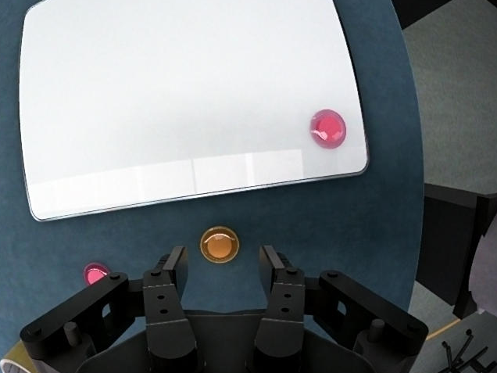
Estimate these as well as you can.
The white board near (101, 70) and the orange whiteboard magnet near (227, 242) sit about 0.170 m from each other.
To grasp the orange whiteboard magnet near (227, 242), the gripper must open about 0.030 m.
The scene depth at the white board near (101, 70) is 0.164 m.
